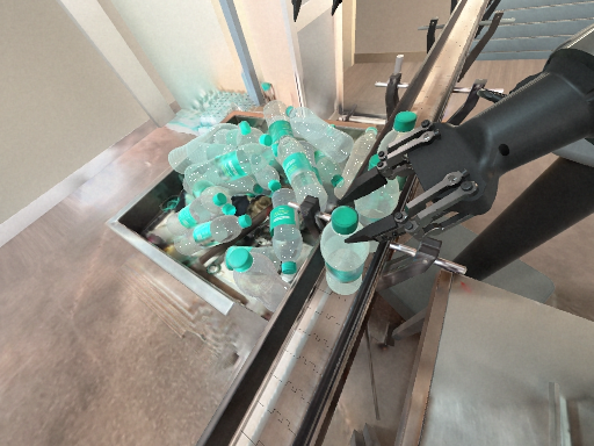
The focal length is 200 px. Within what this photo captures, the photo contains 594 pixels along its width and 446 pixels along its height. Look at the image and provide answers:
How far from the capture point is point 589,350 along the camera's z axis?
37.4cm

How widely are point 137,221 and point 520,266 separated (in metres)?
1.63

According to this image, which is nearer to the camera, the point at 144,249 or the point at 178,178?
the point at 144,249

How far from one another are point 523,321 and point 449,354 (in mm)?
170

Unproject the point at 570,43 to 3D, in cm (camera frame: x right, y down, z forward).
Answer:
(15.3, -10.1, 11.4)

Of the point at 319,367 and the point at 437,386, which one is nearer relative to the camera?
the point at 319,367

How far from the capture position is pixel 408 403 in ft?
1.27

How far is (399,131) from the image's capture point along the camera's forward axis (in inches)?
12.62

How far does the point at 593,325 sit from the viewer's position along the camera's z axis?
0.39m

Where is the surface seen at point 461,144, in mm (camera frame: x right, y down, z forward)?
(129, -61, 159)

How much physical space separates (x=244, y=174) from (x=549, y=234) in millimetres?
845

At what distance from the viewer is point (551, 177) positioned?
1.590 feet

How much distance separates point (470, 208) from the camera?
0.15 metres

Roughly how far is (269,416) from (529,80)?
18.35 inches

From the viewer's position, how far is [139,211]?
2.058ft

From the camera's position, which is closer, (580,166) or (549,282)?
(580,166)

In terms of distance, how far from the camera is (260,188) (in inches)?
23.90
